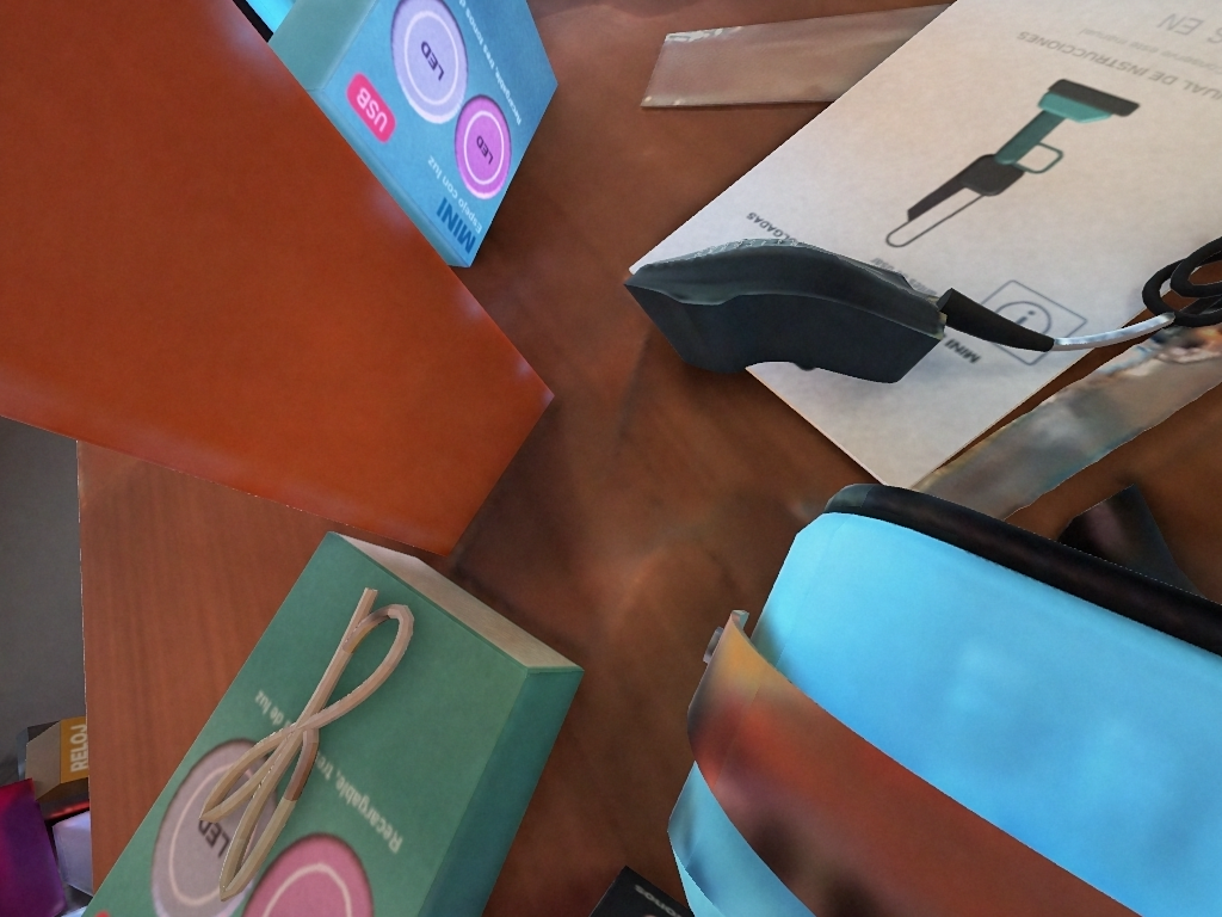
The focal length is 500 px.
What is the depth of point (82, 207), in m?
0.077
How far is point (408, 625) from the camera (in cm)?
13.1
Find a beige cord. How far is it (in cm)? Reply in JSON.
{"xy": [275, 771], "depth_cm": 12.5}
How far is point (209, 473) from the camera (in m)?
0.108
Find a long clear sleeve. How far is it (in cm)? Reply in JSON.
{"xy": [748, 57], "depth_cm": 23.7}
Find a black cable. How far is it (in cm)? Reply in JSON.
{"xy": [967, 318], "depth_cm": 14.0}
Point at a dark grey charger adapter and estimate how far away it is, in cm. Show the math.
Pixel: (788, 299)
Edges: (633, 297), (946, 317)
Apparent size = √((946 − 633)² + (317 − 297)²) = 314 px
True size ≈ 8.7 cm
Depth = focal length × true size / apparent size = 500 × 8.7 / 314 = 13.9 cm
